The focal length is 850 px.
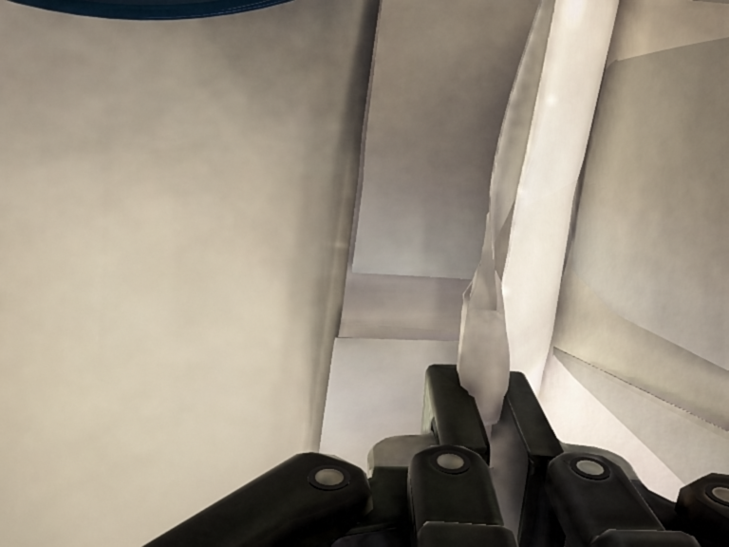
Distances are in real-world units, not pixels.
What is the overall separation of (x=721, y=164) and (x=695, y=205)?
1.0 centimetres

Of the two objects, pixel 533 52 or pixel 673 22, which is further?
pixel 673 22

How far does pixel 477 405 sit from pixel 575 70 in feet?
0.233

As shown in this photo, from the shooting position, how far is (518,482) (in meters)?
0.141

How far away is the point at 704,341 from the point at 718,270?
0.017 m

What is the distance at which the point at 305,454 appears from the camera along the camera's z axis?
125 mm

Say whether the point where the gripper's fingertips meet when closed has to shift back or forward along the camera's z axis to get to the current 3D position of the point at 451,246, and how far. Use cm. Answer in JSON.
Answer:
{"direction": "forward", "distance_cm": 3.7}

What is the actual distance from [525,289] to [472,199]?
0.029 metres

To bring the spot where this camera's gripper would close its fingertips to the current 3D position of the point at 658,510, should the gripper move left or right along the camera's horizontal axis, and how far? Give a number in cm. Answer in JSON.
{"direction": "right", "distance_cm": 2.3}

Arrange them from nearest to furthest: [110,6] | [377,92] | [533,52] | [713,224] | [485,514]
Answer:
[485,514], [110,6], [533,52], [713,224], [377,92]

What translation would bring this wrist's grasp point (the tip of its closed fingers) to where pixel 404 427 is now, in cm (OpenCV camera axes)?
(-1.1, 1.4, 5.7)

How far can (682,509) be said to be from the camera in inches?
4.86

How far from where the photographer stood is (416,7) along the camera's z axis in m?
0.194

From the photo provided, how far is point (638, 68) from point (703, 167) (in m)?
0.029

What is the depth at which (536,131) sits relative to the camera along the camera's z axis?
6.24 inches

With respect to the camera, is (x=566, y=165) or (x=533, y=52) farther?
(x=566, y=165)

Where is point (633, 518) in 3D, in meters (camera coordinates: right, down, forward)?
(0.036, 0.033, 0.115)

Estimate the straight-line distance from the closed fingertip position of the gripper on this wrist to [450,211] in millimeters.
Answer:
54

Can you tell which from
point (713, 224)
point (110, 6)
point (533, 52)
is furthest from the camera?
point (713, 224)

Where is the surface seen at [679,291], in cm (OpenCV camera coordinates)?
(6.9, 0.4, 18.7)

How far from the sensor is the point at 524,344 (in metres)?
0.197

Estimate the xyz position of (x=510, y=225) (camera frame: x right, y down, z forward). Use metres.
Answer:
(0.028, -0.009, 0.165)

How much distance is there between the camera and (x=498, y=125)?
201mm

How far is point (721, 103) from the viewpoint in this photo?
0.578ft

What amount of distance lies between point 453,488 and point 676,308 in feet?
0.301

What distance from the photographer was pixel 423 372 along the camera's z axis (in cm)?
22.3

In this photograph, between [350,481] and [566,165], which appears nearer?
[350,481]
